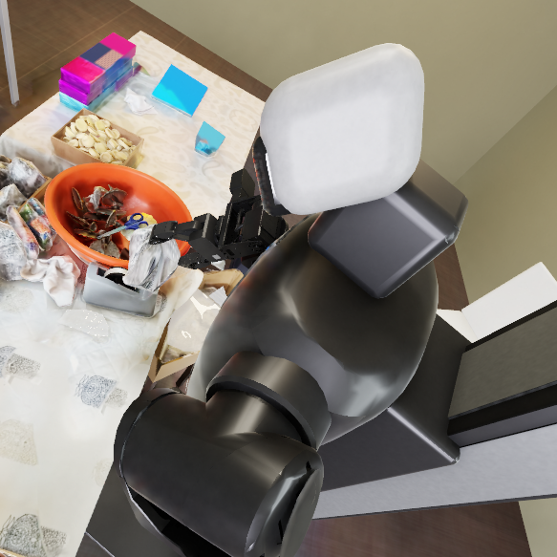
- Could you estimate how far the grey tape dispenser at (x=106, y=293) is from the camera?
- 83.1cm
- Measure the straight-line distance from the grey tape dispenser at (x=106, y=293) to the point at (x=314, y=89).
- 76.7cm
- Which one is closer to the lens, the point at (x=417, y=470) or the point at (x=536, y=448), in this image?
- the point at (x=536, y=448)
- How far does the point at (x=509, y=457) sit from the point at (x=521, y=469)?
- 1.6cm
